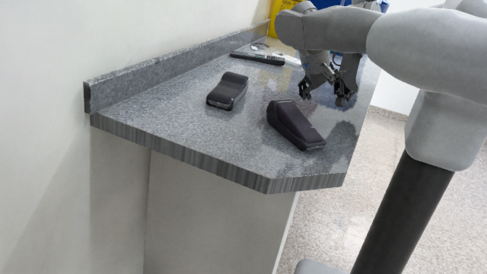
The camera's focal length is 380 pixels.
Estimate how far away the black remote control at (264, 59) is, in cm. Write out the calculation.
Actual span ≈ 20.8 cm
Opposite edges: (229, 54), (285, 62)
Apparent span = √((285 - 229)² + (62 - 54)²) = 57 px
Distance = focal length × actual span / apparent span = 380 × 20.8 / 57 = 138.7 cm
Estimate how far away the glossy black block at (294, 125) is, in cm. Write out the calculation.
Actual span ≈ 7.6 cm
Opposite edges: (282, 136), (306, 117)
Apparent span = √((306 - 282)² + (136 - 117)²) = 31 px
Distance = focal length × actual span / apparent span = 380 × 7.6 / 31 = 93.2 cm
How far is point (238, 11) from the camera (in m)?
1.465
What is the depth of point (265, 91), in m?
1.153
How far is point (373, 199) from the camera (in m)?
2.433
